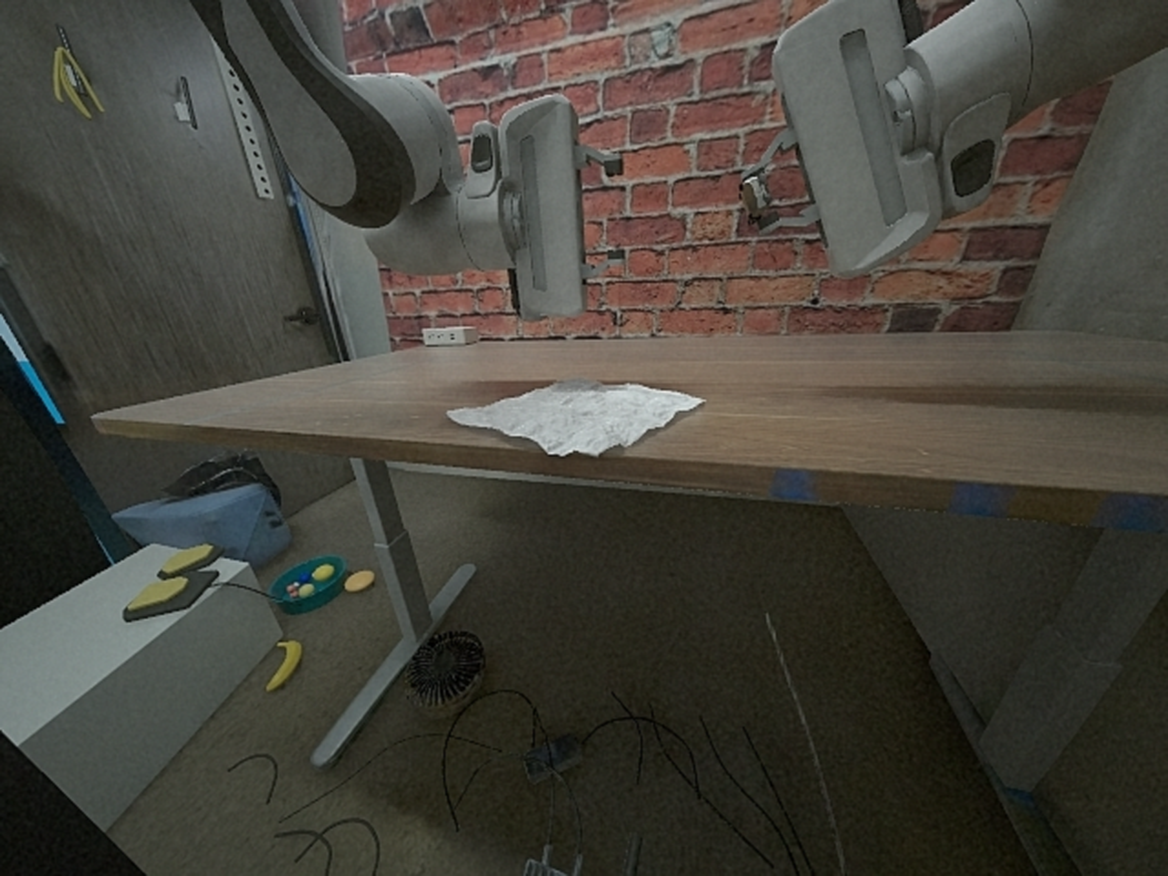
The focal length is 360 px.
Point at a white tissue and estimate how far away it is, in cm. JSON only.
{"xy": [544, 413], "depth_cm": 37.2}
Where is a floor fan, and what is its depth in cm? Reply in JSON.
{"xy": [435, 681], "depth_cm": 96.0}
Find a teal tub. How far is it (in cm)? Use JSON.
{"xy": [280, 592], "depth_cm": 133.4}
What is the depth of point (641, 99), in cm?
79.1
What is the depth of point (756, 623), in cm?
113.8
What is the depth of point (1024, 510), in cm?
21.7
